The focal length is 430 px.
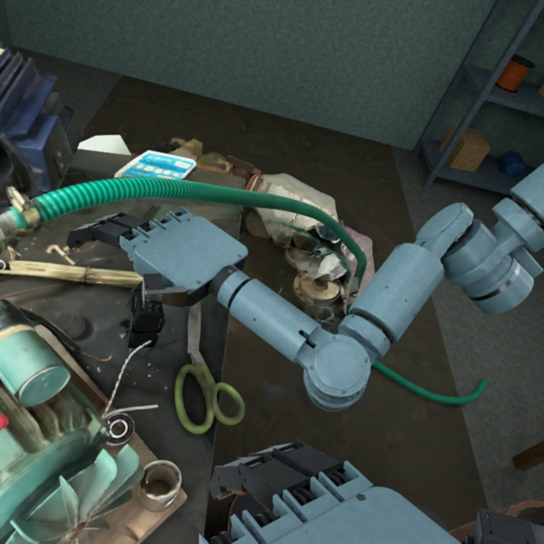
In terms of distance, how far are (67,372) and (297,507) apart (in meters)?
0.192

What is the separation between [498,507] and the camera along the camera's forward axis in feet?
4.464

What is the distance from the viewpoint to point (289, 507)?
227 millimetres

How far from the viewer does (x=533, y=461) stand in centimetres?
140.5

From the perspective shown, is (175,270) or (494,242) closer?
(175,270)

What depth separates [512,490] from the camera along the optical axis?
1.412m

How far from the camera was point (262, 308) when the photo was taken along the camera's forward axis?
1.436 feet

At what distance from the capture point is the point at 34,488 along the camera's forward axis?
0.942ft

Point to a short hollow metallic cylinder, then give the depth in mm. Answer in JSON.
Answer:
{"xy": [153, 501], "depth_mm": 383}

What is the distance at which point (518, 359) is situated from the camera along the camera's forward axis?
1.815 metres

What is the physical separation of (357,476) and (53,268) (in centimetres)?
48.2

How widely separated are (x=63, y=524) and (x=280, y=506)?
0.604ft

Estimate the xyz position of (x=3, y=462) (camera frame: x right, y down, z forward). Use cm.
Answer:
(-17.5, 12.4, 27.8)

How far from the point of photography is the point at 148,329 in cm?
46.3

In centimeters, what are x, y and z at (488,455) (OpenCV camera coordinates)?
(74.9, 63.4, 147.6)

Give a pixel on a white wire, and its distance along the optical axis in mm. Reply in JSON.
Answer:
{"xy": [121, 410], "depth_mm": 371}

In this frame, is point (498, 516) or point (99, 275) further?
point (99, 275)

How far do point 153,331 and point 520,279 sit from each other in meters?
0.442

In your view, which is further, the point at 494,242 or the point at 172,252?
the point at 494,242

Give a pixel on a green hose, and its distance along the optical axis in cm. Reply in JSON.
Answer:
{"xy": [105, 190], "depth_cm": 45.1}

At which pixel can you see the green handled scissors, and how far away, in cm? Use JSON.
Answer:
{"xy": [197, 359], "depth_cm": 54.0}
